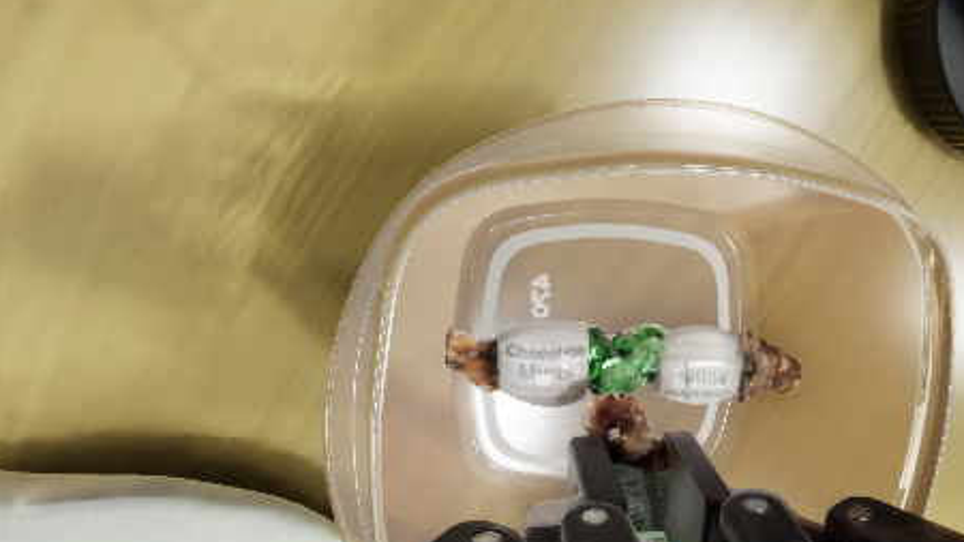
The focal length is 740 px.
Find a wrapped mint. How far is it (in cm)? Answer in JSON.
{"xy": [686, 356], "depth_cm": 17.8}
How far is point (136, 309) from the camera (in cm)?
19.5
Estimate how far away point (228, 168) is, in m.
0.185
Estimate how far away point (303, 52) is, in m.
0.178
